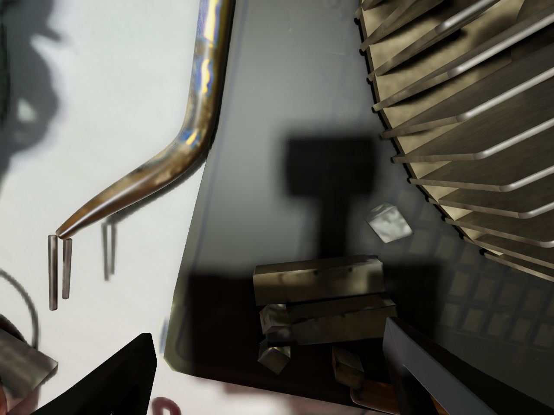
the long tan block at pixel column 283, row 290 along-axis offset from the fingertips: 5.4 cm
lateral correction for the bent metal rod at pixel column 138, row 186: Left
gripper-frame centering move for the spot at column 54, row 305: Left 9.5 cm, down 1.4 cm
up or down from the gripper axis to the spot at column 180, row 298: Down
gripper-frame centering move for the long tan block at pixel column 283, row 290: Right 0.7 cm, down 2.2 cm
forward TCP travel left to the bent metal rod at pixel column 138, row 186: 5.9 cm
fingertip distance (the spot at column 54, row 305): 10.3 cm
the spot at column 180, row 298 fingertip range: 9.6 cm
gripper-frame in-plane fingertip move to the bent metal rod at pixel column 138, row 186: Left 5.8 cm, up 3.4 cm
